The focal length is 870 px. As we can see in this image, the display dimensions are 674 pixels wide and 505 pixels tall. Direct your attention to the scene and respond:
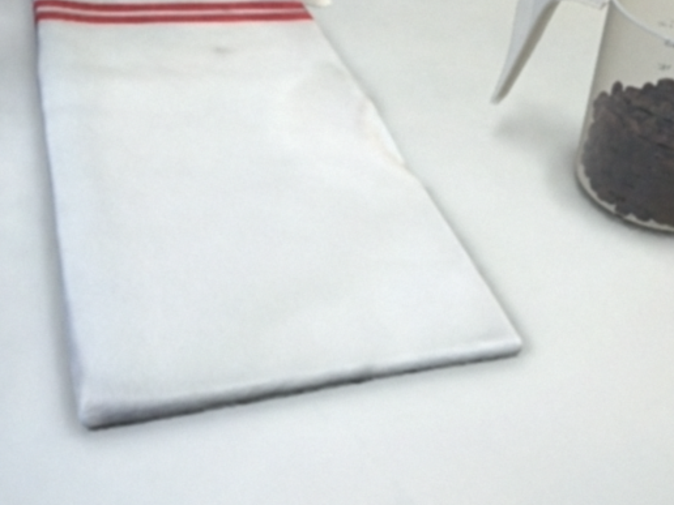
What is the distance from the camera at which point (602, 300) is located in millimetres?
323

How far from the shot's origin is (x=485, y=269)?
329 millimetres

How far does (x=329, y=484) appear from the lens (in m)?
0.250

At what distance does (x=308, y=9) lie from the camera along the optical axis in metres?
0.491

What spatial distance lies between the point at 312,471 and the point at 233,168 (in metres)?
0.141

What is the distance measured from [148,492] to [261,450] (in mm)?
33

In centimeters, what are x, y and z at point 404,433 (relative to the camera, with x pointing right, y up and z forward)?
(2.1, -5.4, 26.6)

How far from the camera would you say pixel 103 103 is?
37.2 cm

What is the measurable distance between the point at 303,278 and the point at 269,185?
55mm

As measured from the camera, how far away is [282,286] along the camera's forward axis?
0.299 m

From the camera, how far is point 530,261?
33.6 centimetres

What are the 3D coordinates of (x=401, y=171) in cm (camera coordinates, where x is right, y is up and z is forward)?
(2.8, 3.5, 36.4)

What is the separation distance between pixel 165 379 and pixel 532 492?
0.112m

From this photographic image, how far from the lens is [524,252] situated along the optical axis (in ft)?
1.114
